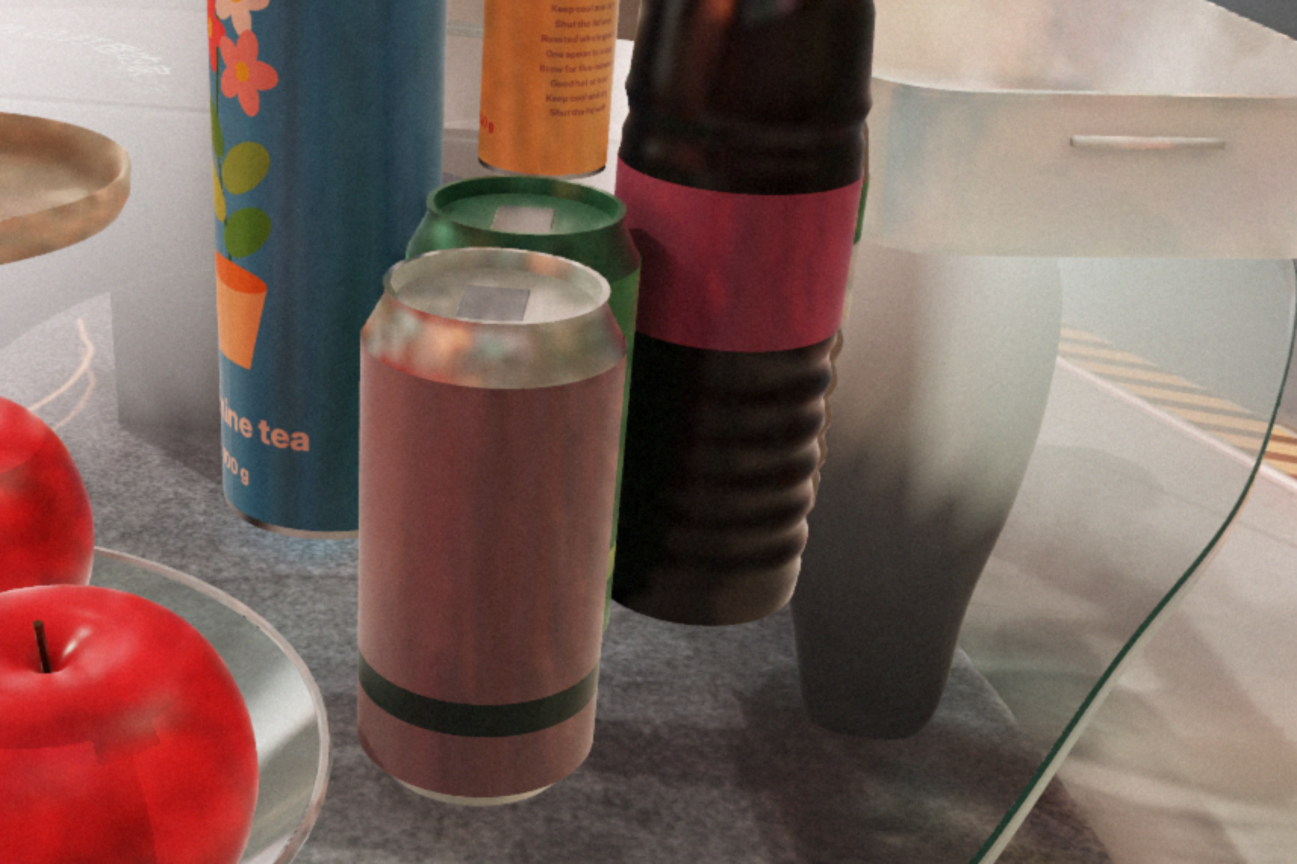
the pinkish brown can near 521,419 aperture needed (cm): 6
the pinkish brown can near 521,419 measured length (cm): 13
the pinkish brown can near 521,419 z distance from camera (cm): 36
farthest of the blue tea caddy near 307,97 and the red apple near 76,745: blue tea caddy
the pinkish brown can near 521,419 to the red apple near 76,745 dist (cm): 11
